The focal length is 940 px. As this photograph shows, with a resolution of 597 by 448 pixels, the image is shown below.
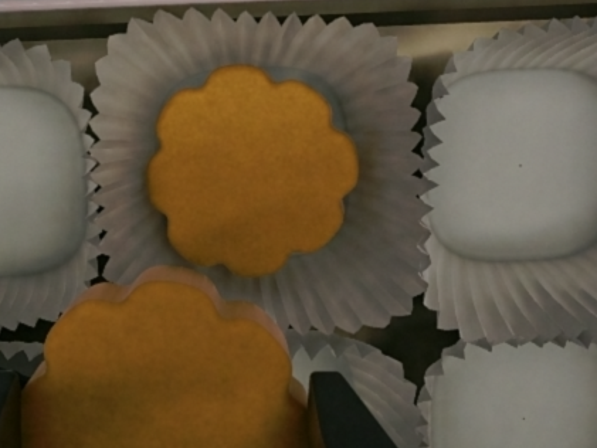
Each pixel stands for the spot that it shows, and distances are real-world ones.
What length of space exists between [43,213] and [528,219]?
0.104 meters

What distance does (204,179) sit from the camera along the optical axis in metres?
0.183

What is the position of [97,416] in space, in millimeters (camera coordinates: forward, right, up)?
(127, -28, -26)

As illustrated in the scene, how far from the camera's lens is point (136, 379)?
127 millimetres

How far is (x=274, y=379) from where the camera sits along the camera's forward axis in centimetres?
12.8

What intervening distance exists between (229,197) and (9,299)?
51mm

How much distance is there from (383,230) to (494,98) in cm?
4.0

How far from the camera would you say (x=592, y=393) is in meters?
0.212

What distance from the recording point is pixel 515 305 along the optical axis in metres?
0.185

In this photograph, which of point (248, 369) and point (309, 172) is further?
point (309, 172)

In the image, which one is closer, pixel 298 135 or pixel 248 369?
pixel 248 369

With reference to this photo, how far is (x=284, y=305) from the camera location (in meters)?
0.178

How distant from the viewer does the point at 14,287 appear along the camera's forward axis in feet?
0.637

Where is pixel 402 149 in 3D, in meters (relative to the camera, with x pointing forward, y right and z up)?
(0.170, 0.018, 0.013)

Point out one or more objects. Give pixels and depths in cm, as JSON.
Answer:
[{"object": "orange scalloped cookie", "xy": [217, 196], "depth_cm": 18.3}]

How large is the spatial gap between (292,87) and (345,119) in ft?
0.075

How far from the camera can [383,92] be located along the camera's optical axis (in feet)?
0.586

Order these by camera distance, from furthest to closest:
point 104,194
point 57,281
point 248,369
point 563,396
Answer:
point 563,396 > point 57,281 > point 104,194 > point 248,369
